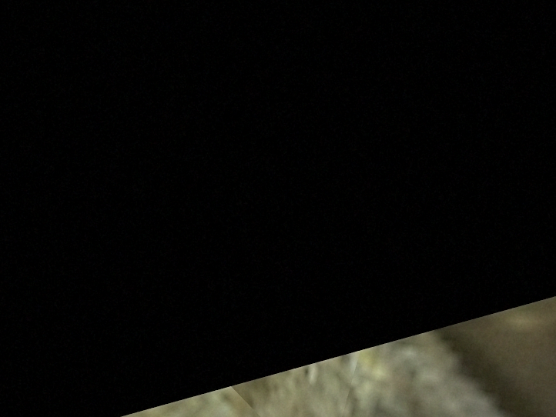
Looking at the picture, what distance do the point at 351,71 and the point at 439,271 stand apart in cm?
107.5

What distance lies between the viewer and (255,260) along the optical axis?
2.303ft

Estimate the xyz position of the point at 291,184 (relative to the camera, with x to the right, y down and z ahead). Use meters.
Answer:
(0.039, -0.070, 0.553)

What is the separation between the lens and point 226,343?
1.009m

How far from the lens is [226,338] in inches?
38.67

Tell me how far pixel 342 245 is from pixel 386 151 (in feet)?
1.218

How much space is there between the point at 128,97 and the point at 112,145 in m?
0.114

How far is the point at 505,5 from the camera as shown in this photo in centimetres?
40.3

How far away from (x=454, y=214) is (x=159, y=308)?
1.227m

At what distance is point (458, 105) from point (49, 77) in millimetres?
915

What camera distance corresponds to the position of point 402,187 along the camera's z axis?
632mm

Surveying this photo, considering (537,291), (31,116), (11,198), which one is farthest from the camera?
(537,291)

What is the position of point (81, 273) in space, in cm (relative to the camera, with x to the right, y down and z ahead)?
(-61.3, 20.3, 59.9)

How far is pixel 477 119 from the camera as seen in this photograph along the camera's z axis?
54.2 cm

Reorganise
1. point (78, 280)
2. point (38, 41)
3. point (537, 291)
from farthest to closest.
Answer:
1. point (537, 291)
2. point (78, 280)
3. point (38, 41)

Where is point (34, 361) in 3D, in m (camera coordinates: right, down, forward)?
(-1.016, 0.637, 0.804)

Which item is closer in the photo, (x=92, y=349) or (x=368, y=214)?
(x=368, y=214)

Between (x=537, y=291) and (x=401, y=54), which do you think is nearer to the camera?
(x=401, y=54)

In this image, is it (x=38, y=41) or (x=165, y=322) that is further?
(x=165, y=322)

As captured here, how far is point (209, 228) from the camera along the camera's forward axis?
1.935 ft

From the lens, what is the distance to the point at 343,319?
109.7 centimetres

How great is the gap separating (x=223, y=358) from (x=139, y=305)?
66.2 cm

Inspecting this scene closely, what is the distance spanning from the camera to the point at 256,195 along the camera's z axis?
554 millimetres
